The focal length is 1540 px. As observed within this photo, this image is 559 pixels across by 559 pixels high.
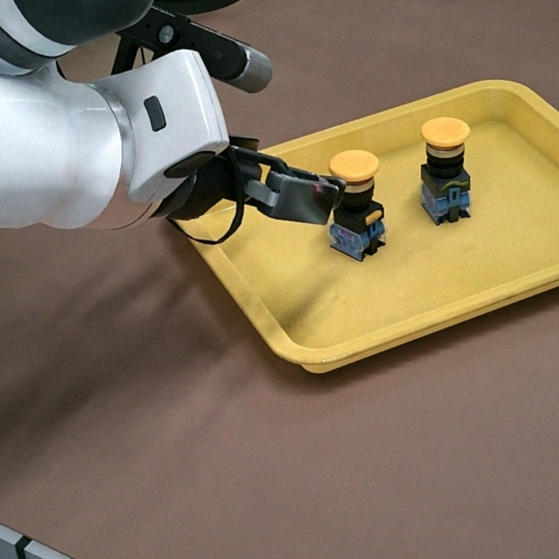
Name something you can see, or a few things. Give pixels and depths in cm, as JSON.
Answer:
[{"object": "button", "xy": [364, 230], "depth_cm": 116.8}]

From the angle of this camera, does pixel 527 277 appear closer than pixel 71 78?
Yes

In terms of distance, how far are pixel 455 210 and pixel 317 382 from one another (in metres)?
0.21

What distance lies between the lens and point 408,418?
1044mm

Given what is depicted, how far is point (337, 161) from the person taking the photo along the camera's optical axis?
1.15 m

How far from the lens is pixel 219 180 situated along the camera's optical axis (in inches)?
38.56

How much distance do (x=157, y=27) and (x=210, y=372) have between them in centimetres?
26.5

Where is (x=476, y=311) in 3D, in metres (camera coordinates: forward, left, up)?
(1.084, -0.139, -0.022)

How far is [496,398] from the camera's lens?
1.05 meters

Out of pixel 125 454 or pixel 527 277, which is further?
pixel 527 277

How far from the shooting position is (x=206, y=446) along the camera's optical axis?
103.7 cm

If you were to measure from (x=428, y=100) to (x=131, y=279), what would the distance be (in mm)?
307

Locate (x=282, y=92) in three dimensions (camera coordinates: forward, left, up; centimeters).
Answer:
(139.5, -0.2, 17.0)

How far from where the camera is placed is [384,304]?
113.9cm

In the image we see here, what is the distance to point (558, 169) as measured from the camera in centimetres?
125.9

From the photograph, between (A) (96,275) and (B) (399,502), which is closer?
(B) (399,502)

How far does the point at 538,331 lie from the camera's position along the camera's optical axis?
1106 millimetres

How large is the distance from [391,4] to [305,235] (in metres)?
0.39
